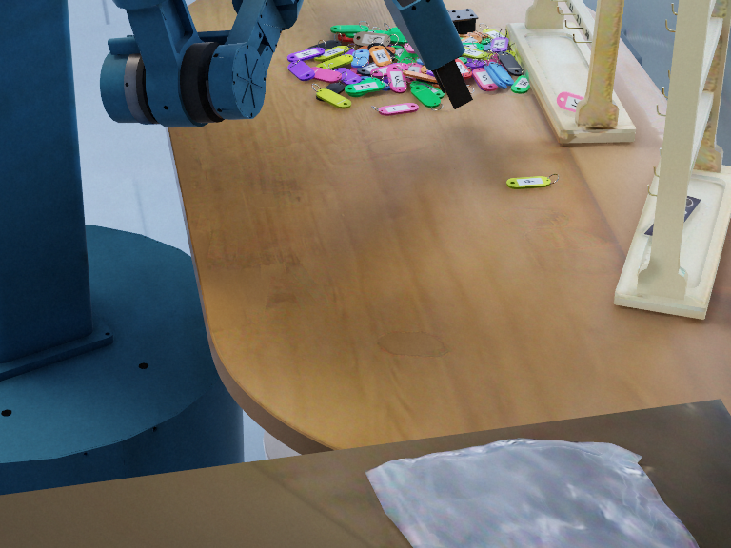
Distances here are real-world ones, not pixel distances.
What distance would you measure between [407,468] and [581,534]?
0.509 ft

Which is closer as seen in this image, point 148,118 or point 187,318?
point 148,118

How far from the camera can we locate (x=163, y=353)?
2282mm

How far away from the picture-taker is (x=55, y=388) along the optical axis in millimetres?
2213

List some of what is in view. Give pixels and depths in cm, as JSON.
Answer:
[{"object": "wooden hook rack", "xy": [538, 50], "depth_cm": 226.5}]

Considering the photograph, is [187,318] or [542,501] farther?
[187,318]

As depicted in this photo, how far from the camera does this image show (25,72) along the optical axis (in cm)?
206.7

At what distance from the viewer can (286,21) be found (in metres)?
1.806

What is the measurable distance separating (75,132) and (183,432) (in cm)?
38.6

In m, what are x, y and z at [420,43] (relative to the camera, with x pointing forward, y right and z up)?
(1.931, 0.059, 0.247)

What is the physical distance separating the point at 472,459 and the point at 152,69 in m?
0.527

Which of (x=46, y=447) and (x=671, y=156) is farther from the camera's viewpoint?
(x=46, y=447)

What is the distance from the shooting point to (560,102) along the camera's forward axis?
2.115 m

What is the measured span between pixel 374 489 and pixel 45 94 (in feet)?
2.786

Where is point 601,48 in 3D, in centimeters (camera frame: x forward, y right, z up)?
(202.8, 26.4, 25.3)

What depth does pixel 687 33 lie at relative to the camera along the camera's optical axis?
163.2 centimetres

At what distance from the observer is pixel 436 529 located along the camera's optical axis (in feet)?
4.546

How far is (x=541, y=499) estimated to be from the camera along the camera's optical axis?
141.9cm
